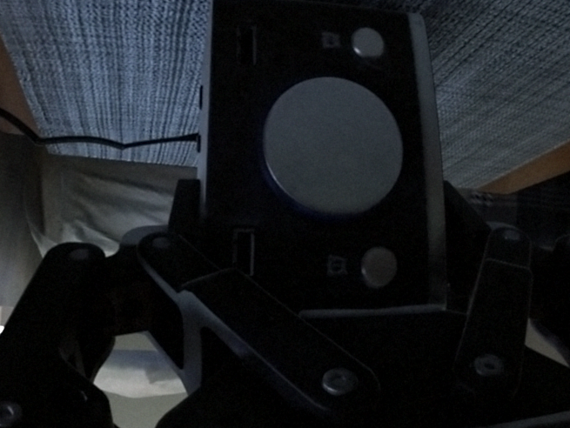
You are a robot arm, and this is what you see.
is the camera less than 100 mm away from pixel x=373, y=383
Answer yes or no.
yes
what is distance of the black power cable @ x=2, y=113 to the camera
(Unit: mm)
175
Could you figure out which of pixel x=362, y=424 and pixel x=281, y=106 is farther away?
pixel x=281, y=106
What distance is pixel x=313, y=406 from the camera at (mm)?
72
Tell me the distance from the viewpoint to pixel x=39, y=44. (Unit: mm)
184
